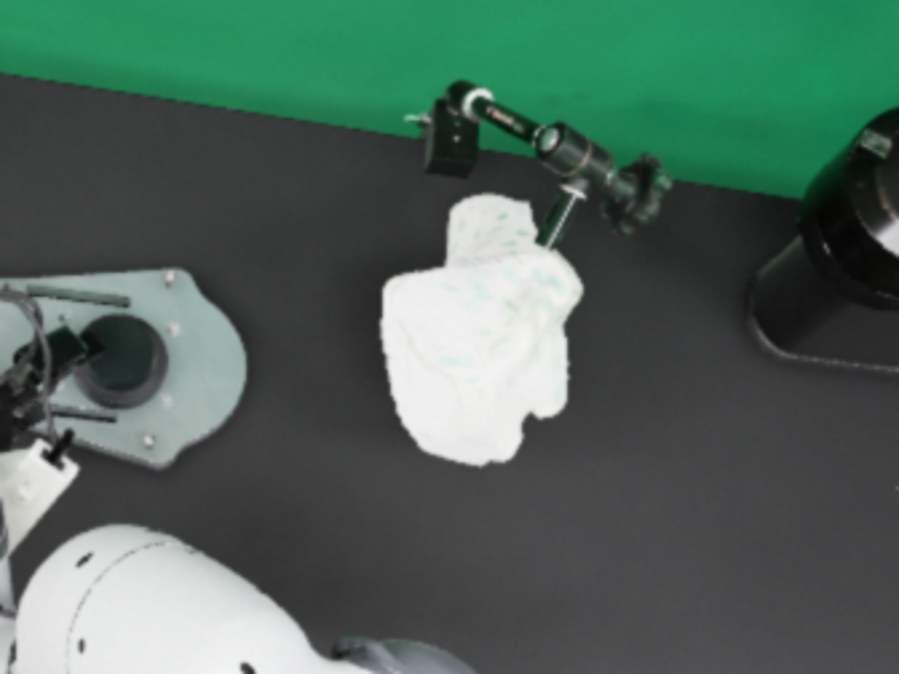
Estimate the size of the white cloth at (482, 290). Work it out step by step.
Physical size ≈ 25.1 cm
Opposite edges: (457, 460), (497, 195)
Size in pixels = √((497 - 457)² + (460 - 195)²) = 268 px
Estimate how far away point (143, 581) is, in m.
0.854
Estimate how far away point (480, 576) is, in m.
1.489
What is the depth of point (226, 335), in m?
1.489
